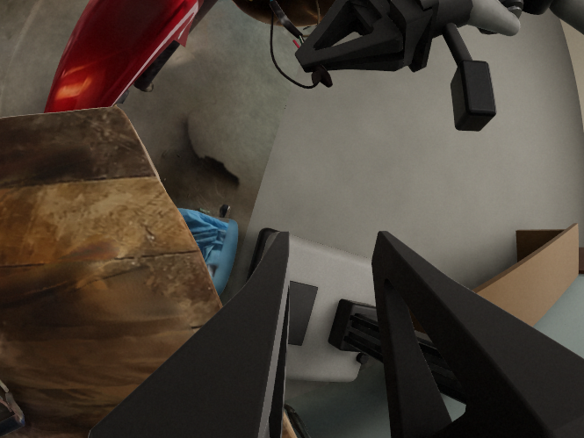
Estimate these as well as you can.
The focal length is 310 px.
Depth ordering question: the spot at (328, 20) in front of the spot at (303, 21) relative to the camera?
Yep
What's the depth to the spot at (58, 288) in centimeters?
13.0 cm
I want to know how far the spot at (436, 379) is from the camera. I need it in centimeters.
57.6 cm
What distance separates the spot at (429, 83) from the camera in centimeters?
149.3 cm
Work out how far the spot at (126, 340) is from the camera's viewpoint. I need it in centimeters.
14.4 cm
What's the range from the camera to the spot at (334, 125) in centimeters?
123.8 cm
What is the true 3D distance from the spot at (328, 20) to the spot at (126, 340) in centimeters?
25.4 cm
